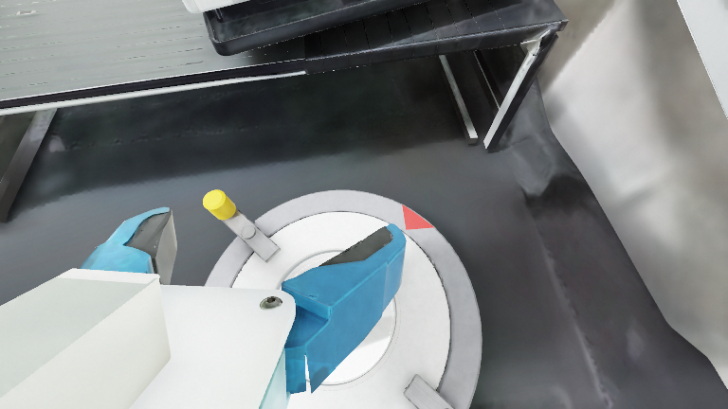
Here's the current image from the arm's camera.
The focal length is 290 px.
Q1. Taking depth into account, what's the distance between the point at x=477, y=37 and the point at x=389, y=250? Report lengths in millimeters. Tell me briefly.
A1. Straight-line distance, the point at x=477, y=37 to the point at x=389, y=250: 182 mm.

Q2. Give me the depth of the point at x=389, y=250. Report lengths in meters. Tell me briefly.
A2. The point at x=389, y=250 sits 0.142 m from the camera.

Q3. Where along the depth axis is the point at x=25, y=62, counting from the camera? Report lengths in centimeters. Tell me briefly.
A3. From the lens, the point at x=25, y=62 is about 22.3 cm away.

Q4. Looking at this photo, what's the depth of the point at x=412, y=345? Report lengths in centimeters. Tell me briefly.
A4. The distance from the camera to the point at x=412, y=345 is 20.7 cm.

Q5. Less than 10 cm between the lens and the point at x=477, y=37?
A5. No.

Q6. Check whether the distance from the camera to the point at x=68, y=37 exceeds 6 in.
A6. Yes.

